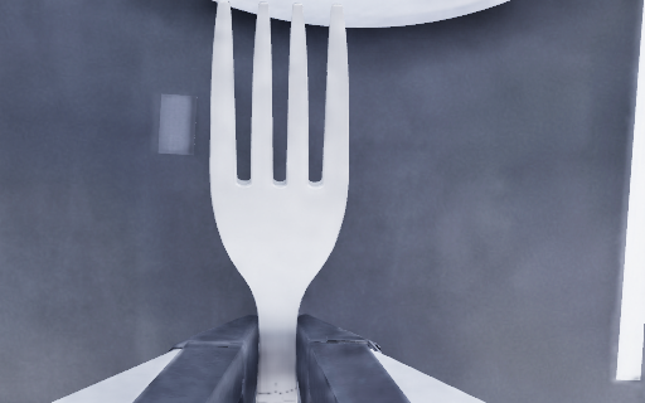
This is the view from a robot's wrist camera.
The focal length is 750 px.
Of the two, the spot at pixel [600, 241] and the white fork at [305, 226], the farther is the spot at pixel [600, 241].
The distance between the camera and the spot at pixel [61, 256] comes out to 9.5 in.
Measured point to point, the spot at pixel [600, 241] and the white fork at [305, 226] are 5.6 in apart.
For the spot at pixel [173, 183] versus the spot at pixel [261, 367], closer to the camera is the spot at pixel [261, 367].
